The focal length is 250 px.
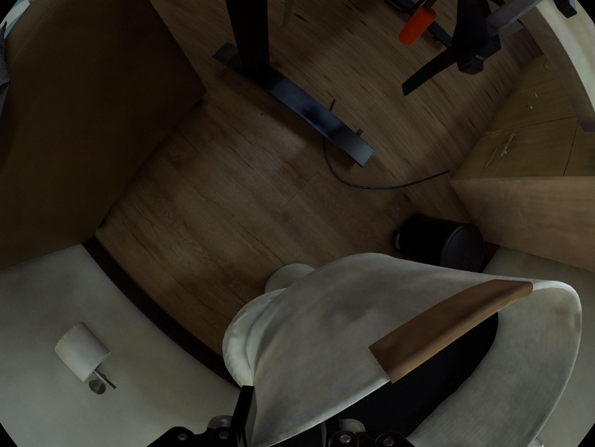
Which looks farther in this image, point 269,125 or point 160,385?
point 269,125

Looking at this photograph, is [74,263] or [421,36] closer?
[74,263]

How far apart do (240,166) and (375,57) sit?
2.316 ft

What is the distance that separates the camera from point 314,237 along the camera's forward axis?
0.883 metres

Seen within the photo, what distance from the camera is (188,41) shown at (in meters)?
0.737

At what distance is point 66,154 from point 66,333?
1.303 ft

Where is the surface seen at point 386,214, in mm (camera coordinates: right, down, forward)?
(339, -35, 899)

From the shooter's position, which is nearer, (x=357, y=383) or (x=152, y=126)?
(x=357, y=383)

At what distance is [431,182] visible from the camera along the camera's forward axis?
90.2 centimetres

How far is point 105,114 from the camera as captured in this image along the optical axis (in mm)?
388

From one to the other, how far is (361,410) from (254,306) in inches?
10.93

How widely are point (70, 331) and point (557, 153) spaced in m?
1.367

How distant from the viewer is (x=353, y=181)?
87.1 centimetres

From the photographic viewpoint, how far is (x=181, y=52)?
0.443 meters

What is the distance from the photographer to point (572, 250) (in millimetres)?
439

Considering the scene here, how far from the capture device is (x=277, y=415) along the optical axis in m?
0.113

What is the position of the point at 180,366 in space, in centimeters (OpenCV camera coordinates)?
(-41.2, 50.3, 70.2)
